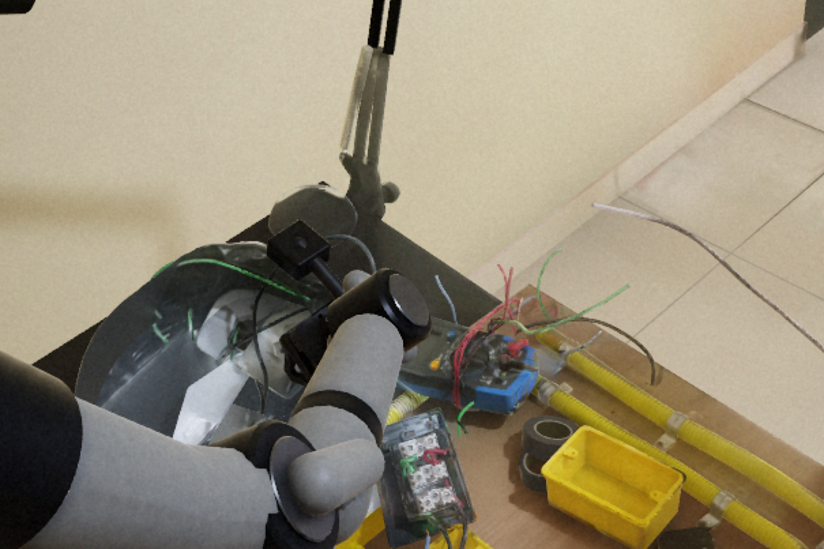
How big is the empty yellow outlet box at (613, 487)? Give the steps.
Physical span ≈ 11.5 cm
Opposite edges: (551, 457), (672, 517)
Apparent span = √((672 - 551)² + (517 - 457)²) = 135 px
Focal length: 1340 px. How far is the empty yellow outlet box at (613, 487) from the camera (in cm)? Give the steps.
Depth = focal length × physical span / apparent span = 1340 × 11.5 / 135 = 114.1 cm
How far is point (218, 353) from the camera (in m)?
1.296
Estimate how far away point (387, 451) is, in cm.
115.2
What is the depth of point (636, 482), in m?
1.179
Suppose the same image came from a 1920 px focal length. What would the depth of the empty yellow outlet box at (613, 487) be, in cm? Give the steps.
Depth = focal length × physical span / apparent span = 1920 × 11.5 / 135 = 163.6 cm
